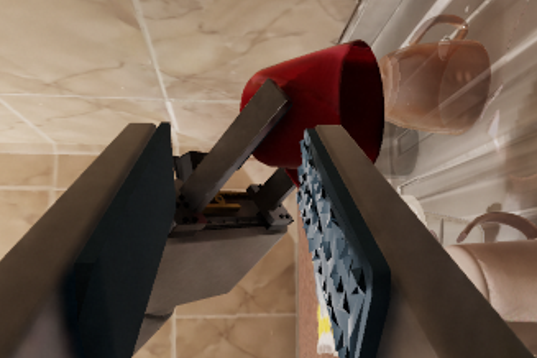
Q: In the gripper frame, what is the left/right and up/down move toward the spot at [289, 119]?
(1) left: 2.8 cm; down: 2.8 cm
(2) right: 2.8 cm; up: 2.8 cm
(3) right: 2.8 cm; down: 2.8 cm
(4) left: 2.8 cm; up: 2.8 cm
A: (3) right: 2.8 cm; down: 2.8 cm
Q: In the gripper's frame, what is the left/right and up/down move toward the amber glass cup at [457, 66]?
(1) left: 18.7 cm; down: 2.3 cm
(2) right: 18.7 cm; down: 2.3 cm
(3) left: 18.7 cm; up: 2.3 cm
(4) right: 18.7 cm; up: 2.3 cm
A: (2) right: 18.7 cm; down: 2.3 cm
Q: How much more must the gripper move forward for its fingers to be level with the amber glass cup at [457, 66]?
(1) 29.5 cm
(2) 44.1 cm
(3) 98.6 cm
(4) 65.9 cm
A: (1) 29.5 cm
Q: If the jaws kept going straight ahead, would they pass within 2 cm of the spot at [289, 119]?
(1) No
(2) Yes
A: (1) No
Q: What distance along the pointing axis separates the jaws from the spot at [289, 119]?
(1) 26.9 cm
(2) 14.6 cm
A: (2) 14.6 cm
